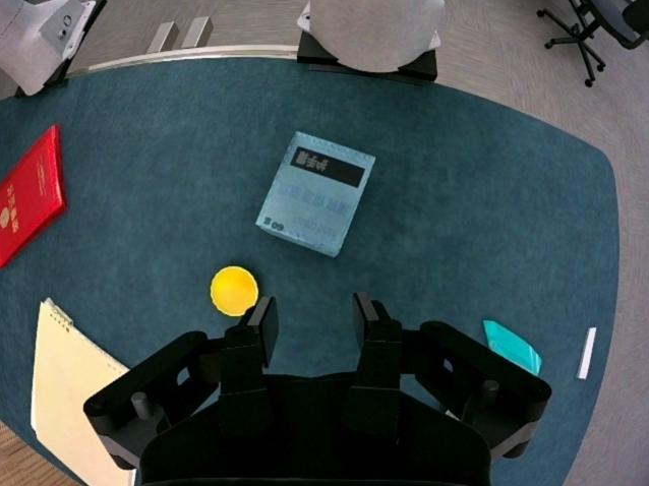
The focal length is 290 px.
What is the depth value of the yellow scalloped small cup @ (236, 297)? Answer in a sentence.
The distance between the lens and the yellow scalloped small cup @ (236, 297) is 28.3 cm.
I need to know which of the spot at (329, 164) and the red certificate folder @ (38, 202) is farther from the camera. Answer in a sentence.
Checking the spot at (329, 164) against the red certificate folder @ (38, 202), the farther from the camera turns out to be the red certificate folder @ (38, 202).
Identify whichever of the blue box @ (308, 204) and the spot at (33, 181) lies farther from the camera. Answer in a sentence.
Looking at the blue box @ (308, 204) and the spot at (33, 181), the one further back is the spot at (33, 181).
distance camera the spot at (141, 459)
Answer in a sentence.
The distance between the lens and the spot at (141, 459) is 4.5 cm.
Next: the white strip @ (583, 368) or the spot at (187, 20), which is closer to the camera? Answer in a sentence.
Comparing the white strip @ (583, 368) and the spot at (187, 20), the smaller distance from the camera belongs to the white strip @ (583, 368).
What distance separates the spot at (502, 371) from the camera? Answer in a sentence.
The camera is separated from the spot at (502, 371) by 7.0 cm.
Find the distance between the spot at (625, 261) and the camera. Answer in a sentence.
Looking through the camera, the spot at (625, 261) is about 104.7 cm away.
